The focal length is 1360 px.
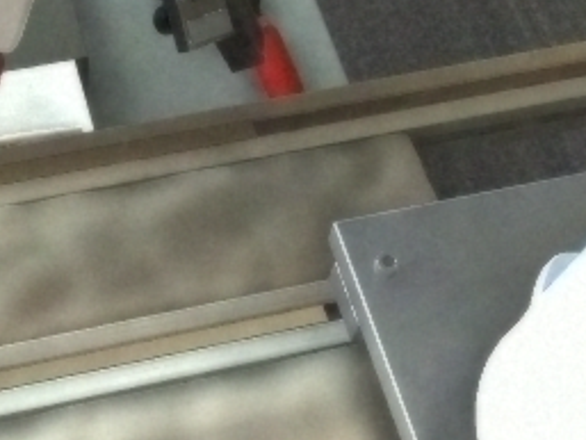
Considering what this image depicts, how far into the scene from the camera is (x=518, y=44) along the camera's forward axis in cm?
189.3

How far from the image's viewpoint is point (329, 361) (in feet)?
2.412

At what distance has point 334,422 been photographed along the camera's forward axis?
0.719 meters

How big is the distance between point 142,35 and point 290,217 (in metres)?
0.531

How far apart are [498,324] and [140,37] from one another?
640 mm

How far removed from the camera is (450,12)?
6.253 feet

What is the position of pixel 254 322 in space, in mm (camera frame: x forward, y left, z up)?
(741, 21, -56)

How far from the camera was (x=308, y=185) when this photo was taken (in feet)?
2.596

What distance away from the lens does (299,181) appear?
2.598 feet

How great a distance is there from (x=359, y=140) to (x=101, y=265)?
0.573ft

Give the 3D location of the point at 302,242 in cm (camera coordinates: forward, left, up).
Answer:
(77.1, -0.5, -1.3)

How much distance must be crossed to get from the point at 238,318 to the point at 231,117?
5.20 inches

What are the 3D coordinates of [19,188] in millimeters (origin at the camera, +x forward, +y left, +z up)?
(760, 155, 18)

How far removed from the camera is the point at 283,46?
123.7 cm

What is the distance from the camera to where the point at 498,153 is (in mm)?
1796

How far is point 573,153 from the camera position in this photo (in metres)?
1.812

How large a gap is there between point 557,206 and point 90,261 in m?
0.255
